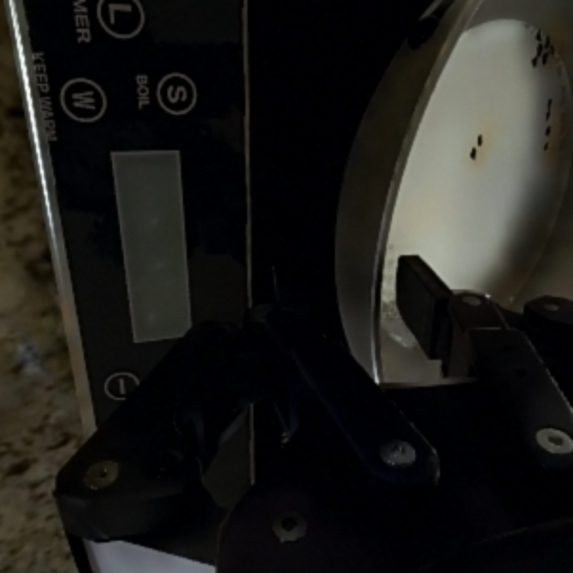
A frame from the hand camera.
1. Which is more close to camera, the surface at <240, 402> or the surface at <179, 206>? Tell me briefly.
Closer: the surface at <240, 402>
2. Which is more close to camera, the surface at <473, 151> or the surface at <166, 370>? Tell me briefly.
Closer: the surface at <166, 370>
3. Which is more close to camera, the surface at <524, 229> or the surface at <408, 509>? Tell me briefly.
Closer: the surface at <408, 509>
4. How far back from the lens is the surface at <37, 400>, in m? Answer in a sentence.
I'd say 0.222 meters.
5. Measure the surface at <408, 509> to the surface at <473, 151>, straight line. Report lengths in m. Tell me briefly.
Looks like 0.214 meters.
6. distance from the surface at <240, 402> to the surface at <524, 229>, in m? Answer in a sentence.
The distance is about 0.249 meters.
